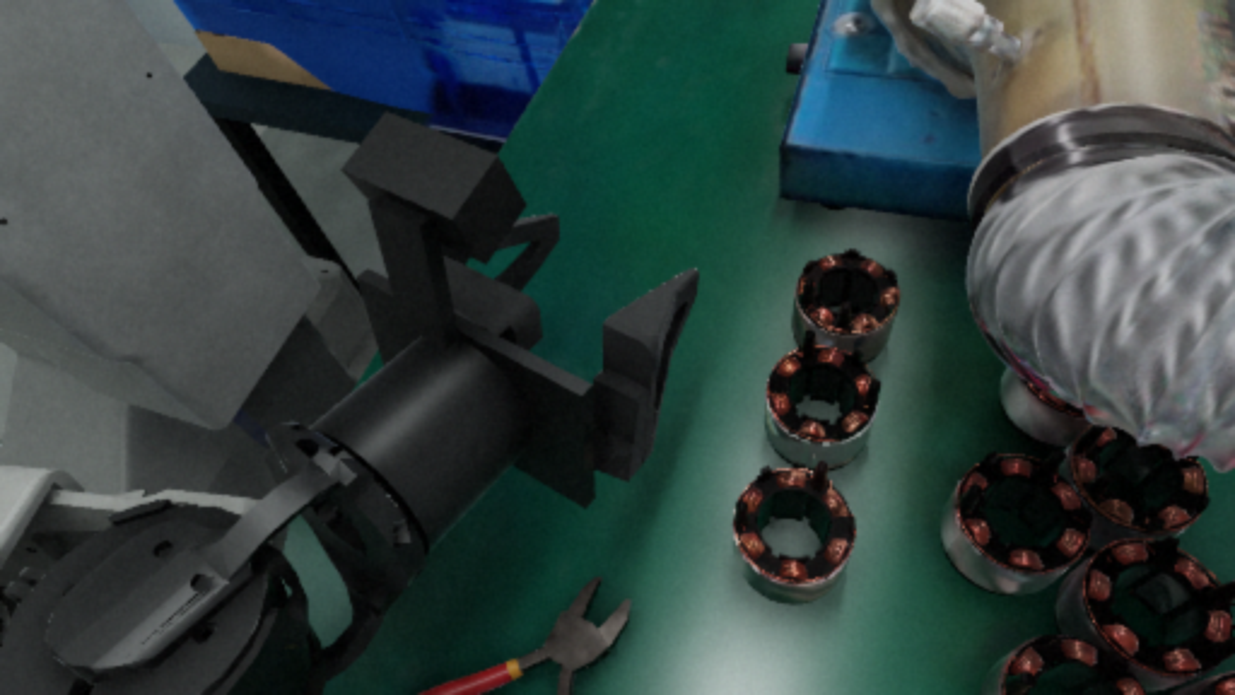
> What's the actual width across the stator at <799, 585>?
4.9cm
